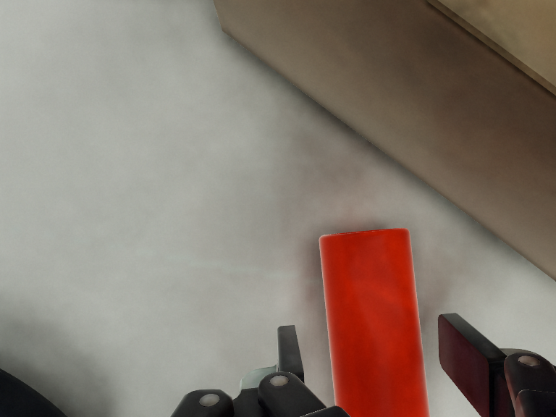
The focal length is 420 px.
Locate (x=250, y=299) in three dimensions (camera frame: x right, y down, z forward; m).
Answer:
(-0.012, 0.040, 0.188)

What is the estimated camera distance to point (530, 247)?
0.170 metres

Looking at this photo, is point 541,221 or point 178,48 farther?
point 178,48

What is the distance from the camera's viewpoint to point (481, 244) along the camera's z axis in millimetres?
189

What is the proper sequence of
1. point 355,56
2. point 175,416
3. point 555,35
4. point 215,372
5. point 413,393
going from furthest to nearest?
point 215,372 → point 413,393 → point 355,56 → point 175,416 → point 555,35

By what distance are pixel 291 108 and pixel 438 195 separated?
0.077 metres

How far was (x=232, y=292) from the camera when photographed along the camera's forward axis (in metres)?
0.188

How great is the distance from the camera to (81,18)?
195 millimetres

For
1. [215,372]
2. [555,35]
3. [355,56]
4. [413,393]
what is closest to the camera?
[555,35]

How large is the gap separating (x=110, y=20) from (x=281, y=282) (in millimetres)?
144

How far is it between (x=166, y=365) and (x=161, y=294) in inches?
1.22

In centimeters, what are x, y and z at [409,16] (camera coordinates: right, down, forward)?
(2.9, -4.2, 9.2)

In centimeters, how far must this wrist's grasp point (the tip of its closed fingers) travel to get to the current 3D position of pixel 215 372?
6.9

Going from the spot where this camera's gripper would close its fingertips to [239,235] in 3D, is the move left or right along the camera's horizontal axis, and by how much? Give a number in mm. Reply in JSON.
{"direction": "left", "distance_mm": 51}

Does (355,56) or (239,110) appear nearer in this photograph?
(355,56)

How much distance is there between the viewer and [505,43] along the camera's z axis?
3.20 inches

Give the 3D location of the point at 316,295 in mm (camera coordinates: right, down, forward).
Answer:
(17, 38, 188)

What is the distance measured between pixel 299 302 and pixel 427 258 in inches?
2.38

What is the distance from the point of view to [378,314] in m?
0.154

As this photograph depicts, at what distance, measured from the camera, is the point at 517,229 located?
0.532 ft

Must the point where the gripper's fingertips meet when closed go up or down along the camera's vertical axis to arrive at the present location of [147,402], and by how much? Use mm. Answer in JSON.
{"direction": "down", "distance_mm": 35}

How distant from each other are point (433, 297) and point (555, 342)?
0.186ft

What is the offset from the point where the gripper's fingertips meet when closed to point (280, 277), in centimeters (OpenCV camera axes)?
(-3.3, -2.0, 2.5)

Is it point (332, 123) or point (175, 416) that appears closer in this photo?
point (175, 416)

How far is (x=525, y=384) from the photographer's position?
0.341ft

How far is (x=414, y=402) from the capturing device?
0.152 metres

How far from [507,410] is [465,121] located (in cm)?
8.0
